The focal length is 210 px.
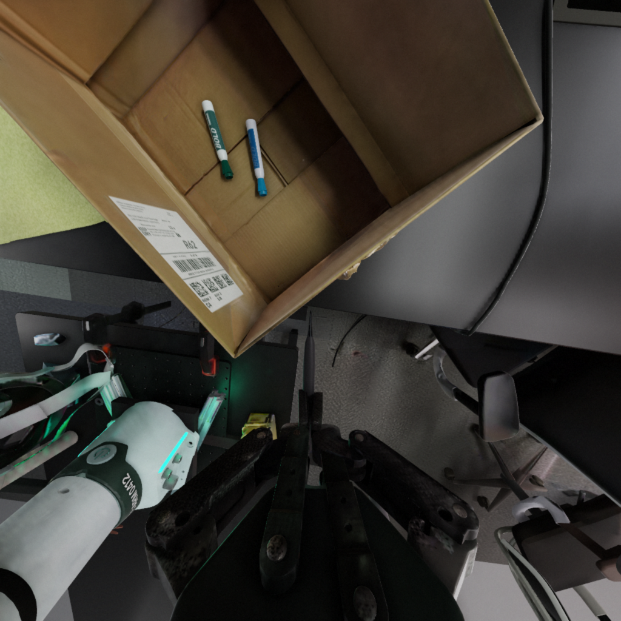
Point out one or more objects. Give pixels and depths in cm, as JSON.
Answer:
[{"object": "green marker", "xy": [207, 110], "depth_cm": 37.5}]

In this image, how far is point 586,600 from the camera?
0.982 meters

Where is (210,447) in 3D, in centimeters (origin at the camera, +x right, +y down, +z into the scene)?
(-23.9, 32.7, 50.2)

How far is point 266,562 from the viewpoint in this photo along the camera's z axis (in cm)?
6.3

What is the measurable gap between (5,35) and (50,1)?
66 millimetres

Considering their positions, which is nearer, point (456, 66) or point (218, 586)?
point (218, 586)

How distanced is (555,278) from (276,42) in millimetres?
708

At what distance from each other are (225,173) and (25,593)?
58.1cm

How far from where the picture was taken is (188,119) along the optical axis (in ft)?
1.293

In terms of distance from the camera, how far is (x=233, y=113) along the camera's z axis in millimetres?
389

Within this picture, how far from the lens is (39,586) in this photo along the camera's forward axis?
217mm

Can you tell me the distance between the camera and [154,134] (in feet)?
1.313

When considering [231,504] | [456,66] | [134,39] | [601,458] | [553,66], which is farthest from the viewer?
[601,458]

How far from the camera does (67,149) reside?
0.672ft

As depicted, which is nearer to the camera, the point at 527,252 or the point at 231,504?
the point at 231,504

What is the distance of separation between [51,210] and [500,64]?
749mm

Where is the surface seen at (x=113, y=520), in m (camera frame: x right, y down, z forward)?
(-0.279, 0.297, 0.298)

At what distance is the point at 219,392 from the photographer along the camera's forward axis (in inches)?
18.42
